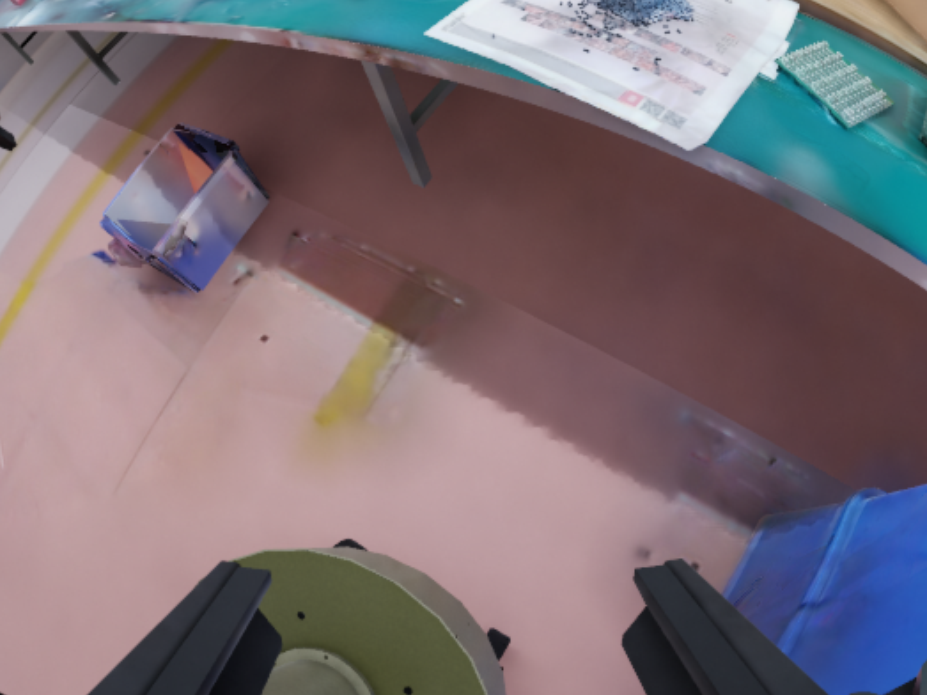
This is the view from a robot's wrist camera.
Input: What's the distance from my viewpoint to the newspaper located at column 685, row 117?
A) 327 mm
B) 499 mm
Output: A) 327 mm
Input: Could you tell me how far to the left or right the newspaper located at column 685, row 117 is from the fingers?
A) 177 mm to the left
B) 177 mm to the right
Output: B) 177 mm to the right
Input: What vertical correction in the tool frame aligns the tool tip with pixel column 830, row 218?
A) 129 mm down
B) 129 mm up
Output: B) 129 mm up
